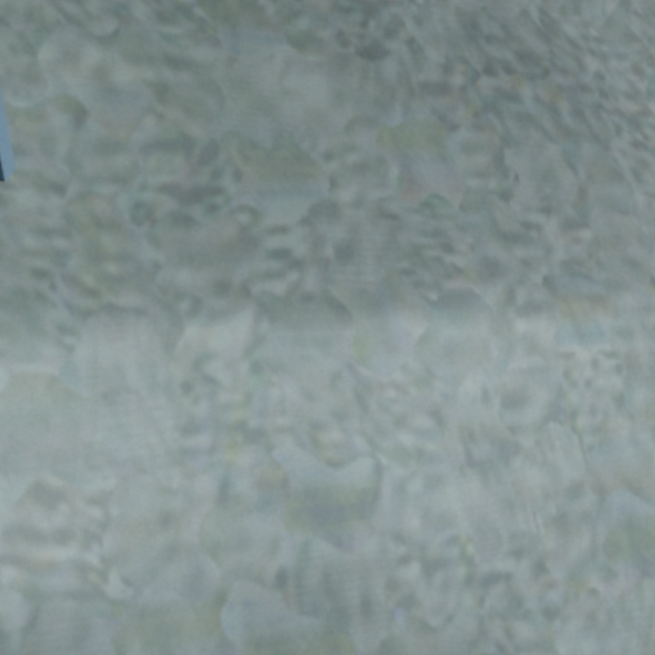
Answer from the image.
> depth of the spot at x=474, y=238
Use mm.
Its depth is about 1000 millimeters.
> From where this photo was taken, how far away is the spot at x=612, y=602? Use mm.
It's about 942 millimeters away.
> Tell me the distance between the camera and the spot at x=437, y=499. Use mm.
The spot at x=437, y=499 sits about 898 millimeters away.
> What distance separates the spot at x=385, y=82 from the camera? Use mm.
The depth is 1011 millimeters.
